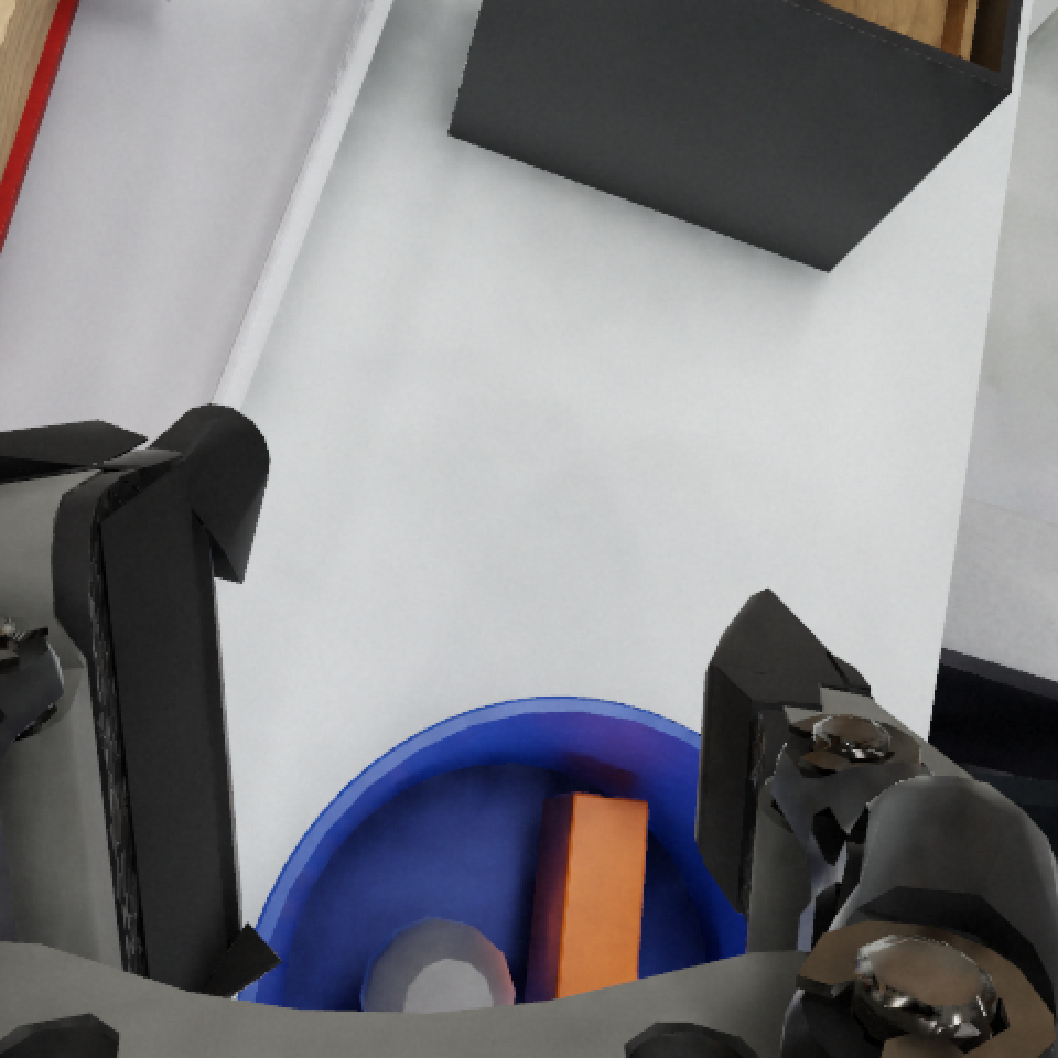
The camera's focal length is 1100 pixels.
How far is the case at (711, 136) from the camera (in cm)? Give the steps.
Real size ≈ 14.4 cm
Edge pixels: (454, 136), (965, 136)
Apparent size = 965 − 454 = 511 px
Distance = focal length × real size ÷ apparent size = 1100 × 14.4 ÷ 511 = 31.0 cm
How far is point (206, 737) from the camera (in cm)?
10.5
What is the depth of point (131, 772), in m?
0.091
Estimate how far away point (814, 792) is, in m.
0.068
